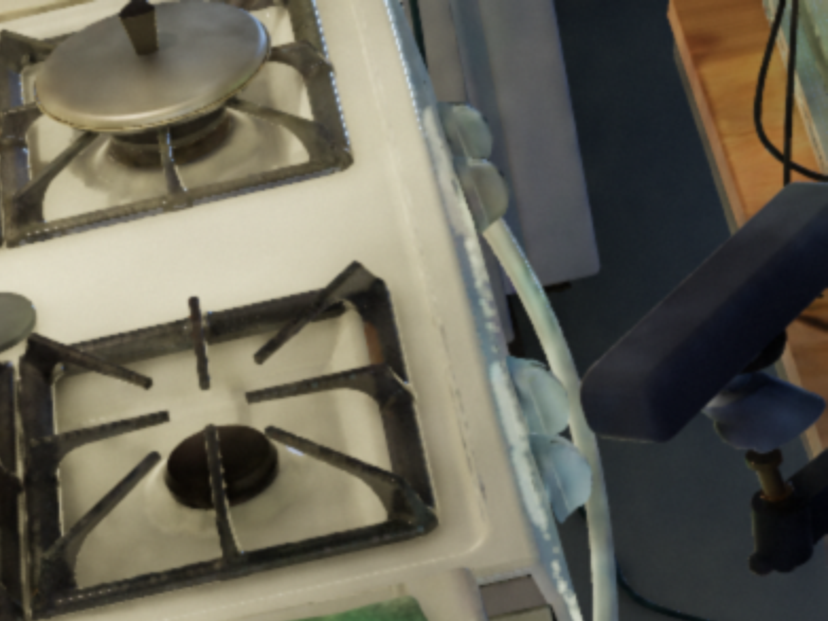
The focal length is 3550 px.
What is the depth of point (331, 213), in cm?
224.3
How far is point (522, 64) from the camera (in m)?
3.480
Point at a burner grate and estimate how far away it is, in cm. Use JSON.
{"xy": [45, 363], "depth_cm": 214.6}
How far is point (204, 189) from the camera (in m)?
2.287
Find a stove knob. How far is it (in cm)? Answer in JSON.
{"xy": [532, 391], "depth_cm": 213.6}
